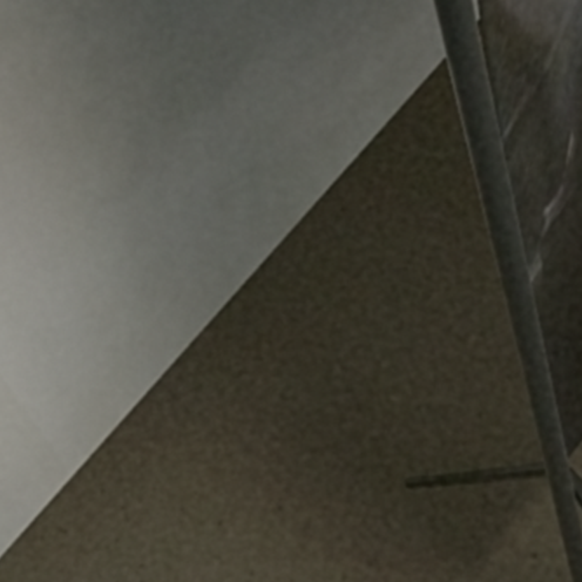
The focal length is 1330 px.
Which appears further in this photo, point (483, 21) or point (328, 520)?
point (328, 520)

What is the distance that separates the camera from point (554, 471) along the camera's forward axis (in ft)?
4.08

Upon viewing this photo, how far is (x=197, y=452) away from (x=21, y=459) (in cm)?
24.7

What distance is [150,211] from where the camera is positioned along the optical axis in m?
1.84

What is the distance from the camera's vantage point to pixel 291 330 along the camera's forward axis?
6.605 ft

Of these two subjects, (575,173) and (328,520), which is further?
(328,520)

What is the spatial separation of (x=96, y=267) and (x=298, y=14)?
47.3 cm

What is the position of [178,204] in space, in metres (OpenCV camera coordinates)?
(-0.159, -0.122, 1.881)

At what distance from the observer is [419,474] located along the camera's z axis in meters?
1.82

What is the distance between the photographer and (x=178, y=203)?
1.88 m

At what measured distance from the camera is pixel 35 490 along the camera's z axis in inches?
74.75

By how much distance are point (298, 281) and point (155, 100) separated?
0.44m

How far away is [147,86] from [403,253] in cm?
52.7

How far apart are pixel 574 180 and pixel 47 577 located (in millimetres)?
1093

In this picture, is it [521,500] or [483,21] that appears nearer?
[483,21]

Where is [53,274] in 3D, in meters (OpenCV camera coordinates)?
(-0.309, -0.022, 1.739)

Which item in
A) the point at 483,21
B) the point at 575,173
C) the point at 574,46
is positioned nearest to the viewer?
the point at 483,21

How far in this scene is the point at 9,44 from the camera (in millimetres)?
1517

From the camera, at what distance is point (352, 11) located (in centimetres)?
201.5

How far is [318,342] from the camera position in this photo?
1.99 m

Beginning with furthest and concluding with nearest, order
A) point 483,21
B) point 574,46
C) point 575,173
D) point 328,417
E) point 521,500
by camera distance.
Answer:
point 328,417 → point 521,500 → point 575,173 → point 574,46 → point 483,21

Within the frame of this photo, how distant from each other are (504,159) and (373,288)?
3.798ft

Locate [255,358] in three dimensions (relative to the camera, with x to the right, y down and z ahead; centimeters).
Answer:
(-5.3, 9.8, 199.9)
